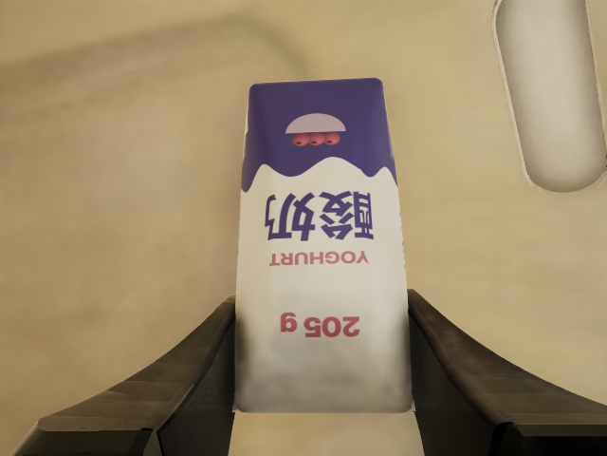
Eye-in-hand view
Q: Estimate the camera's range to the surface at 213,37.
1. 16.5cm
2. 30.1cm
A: 1. 16.5cm
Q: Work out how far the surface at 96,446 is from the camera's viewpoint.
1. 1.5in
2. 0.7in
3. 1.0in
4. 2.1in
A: 4. 2.1in
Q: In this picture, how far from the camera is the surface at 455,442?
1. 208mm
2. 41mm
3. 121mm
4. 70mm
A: 4. 70mm
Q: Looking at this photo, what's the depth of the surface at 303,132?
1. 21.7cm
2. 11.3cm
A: 2. 11.3cm
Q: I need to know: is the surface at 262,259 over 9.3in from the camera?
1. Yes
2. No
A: 2. No
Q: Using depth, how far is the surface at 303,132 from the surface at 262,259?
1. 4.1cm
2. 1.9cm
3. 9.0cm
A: 1. 4.1cm
